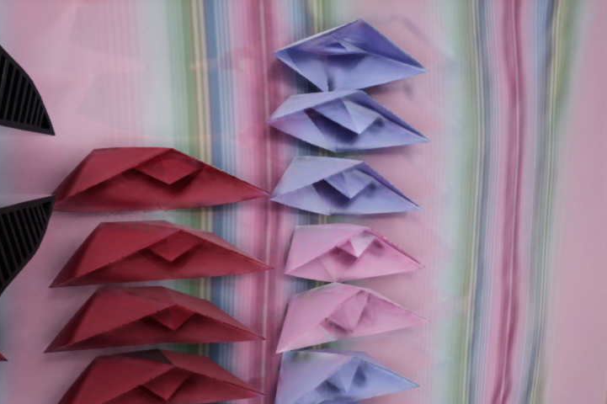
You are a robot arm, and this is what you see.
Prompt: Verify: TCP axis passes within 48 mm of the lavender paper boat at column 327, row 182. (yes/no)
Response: no

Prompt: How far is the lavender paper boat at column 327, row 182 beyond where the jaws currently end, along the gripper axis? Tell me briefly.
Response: Roughly 118 mm.

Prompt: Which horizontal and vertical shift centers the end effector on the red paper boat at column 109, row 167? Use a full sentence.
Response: Move 7 mm to the right and 1 mm down to align with the red paper boat at column 109, row 167.

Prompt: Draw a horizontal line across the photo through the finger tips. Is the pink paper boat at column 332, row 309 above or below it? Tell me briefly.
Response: In the photo, the pink paper boat at column 332, row 309 is below the finger tips.

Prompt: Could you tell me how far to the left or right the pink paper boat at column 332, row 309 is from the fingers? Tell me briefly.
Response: From here, 92 mm to the right.

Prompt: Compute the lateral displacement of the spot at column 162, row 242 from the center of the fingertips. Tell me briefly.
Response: 22 mm to the right, approximately.

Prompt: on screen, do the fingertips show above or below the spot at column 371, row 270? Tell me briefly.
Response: The fingertips appear above the spot at column 371, row 270 in the shot.

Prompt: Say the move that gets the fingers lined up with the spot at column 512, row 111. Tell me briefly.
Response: Shift 192 mm to the right and 29 mm up.

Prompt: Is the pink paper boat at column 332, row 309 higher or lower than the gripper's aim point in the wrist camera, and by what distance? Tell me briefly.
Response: Around 67 mm down, I think.

